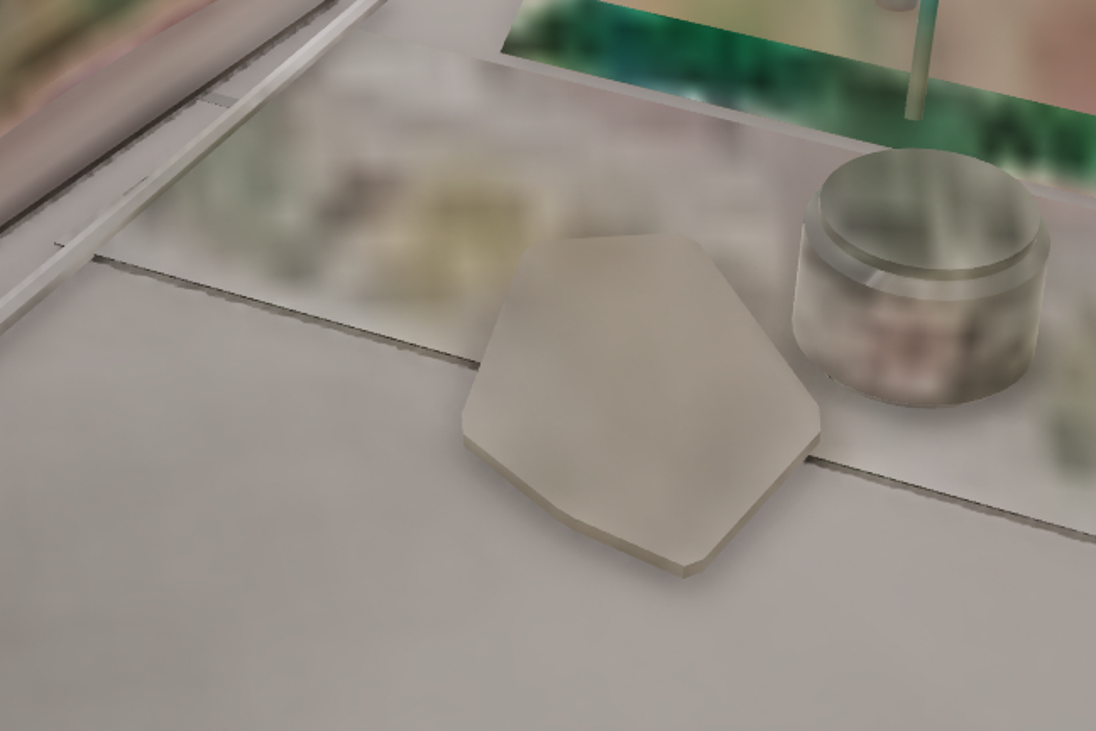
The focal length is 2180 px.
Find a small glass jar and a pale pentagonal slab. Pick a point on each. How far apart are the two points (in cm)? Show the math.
Small glass jar: pixel (902, 302), depth ≈ 46.9 cm
Pale pentagonal slab: pixel (687, 418), depth ≈ 47.7 cm
Offset across the image ≈ 5.2 cm
Depth offset = 47.7 - 46.9 = 0.8 cm
Straight-line distance = √(offset across the image² + depth offset²) = √(5.2² + 0.8²) = 5.3 cm
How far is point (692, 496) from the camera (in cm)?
45.7
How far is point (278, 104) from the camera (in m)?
0.591
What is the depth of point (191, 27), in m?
0.623
